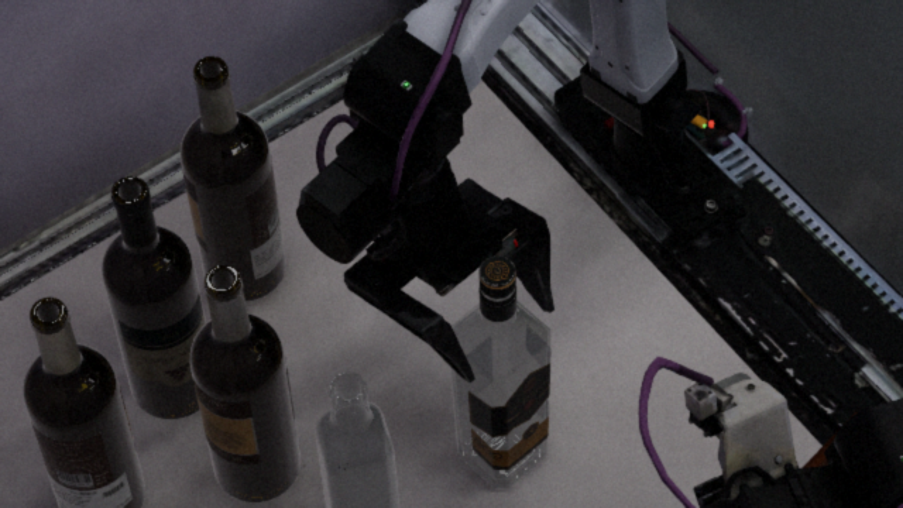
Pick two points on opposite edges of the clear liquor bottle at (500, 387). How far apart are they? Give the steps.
Real span ≈ 7.9 cm
Opposite edges: (451, 386), (549, 389)
Span in pixels = sqrt((549 - 451)^2 + (389 - 386)^2) = 98 px
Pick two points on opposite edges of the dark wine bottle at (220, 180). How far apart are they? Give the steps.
Real span ≈ 7.4 cm
Opposite edges: (186, 187), (273, 170)
Span in pixels = sqrt((273 - 186)^2 + (187 - 170)^2) = 89 px
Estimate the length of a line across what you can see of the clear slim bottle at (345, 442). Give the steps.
Real span ≈ 5.9 cm
Opposite edges: (317, 447), (390, 436)
Span in pixels = sqrt((390 - 317)^2 + (447 - 436)^2) = 74 px
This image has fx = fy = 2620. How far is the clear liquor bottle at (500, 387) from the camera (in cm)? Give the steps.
Depth = focal length * real span / span in pixels = 2620 * 7.9 / 98 = 211.2 cm
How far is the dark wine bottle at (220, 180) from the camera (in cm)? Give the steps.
Depth = focal length * real span / span in pixels = 2620 * 7.4 / 89 = 217.8 cm
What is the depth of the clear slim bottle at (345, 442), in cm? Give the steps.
Depth = focal length * real span / span in pixels = 2620 * 5.9 / 74 = 208.9 cm
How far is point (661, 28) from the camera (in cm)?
217.1
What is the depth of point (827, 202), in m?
2.350
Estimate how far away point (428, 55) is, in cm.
190.0
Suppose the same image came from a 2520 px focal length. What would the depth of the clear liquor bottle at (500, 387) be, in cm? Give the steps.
Depth = focal length * real span / span in pixels = 2520 * 7.9 / 98 = 203.1 cm
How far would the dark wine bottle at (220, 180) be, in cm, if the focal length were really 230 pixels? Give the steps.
Depth = focal length * real span / span in pixels = 230 * 7.4 / 89 = 19.1 cm
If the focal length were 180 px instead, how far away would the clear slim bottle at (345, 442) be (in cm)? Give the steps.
Depth = focal length * real span / span in pixels = 180 * 5.9 / 74 = 14.4 cm
